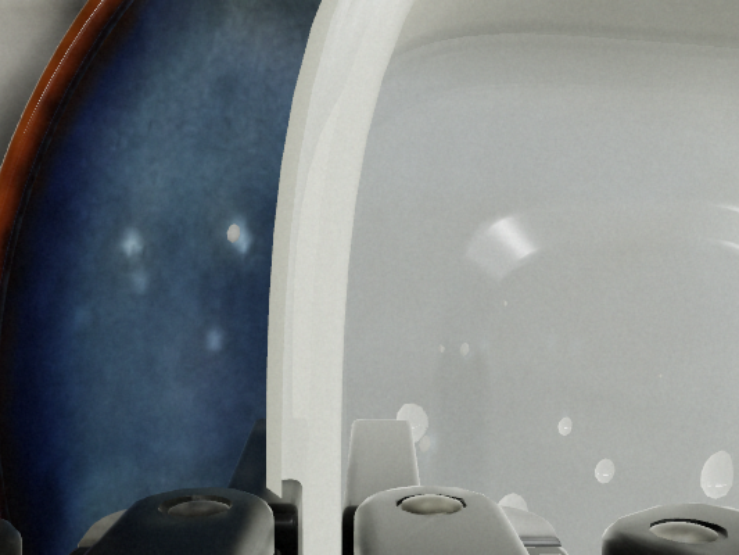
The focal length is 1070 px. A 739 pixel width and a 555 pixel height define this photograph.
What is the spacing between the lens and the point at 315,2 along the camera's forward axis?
19.3 centimetres

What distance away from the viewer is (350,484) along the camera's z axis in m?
0.099

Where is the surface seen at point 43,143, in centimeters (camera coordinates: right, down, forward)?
(-5.0, -2.0, 16.2)

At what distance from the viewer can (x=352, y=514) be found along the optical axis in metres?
0.091

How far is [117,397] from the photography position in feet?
0.604

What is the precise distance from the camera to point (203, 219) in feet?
0.621

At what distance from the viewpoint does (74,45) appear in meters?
0.160

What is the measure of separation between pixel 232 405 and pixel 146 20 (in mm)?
70

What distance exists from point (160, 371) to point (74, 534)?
0.101ft

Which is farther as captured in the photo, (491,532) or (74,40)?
(74,40)

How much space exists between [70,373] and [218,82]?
0.056 metres

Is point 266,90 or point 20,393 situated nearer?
point 20,393

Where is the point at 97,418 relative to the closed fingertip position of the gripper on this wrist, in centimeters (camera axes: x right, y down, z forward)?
(-4.2, -0.3, 5.3)

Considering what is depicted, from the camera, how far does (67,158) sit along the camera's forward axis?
16.8 centimetres

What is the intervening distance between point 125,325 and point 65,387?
0.015 meters

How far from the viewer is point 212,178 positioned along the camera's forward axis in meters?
0.189

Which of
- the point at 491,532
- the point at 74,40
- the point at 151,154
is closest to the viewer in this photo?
the point at 491,532

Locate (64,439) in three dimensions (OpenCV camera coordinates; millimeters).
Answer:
(-51, 27, 177)

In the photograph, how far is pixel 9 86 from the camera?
18.4cm

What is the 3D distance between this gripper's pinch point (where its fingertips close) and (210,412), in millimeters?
70

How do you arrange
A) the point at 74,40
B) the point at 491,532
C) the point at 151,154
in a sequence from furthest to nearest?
the point at 151,154, the point at 74,40, the point at 491,532

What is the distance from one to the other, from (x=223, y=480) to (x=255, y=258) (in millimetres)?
41

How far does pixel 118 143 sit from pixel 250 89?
27 millimetres

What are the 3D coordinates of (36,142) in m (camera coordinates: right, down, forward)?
(-0.050, -0.020, 0.160)

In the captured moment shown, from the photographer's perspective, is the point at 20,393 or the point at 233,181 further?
the point at 233,181

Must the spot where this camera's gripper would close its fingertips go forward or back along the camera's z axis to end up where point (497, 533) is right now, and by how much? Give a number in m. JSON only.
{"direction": "back", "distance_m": 0.052}
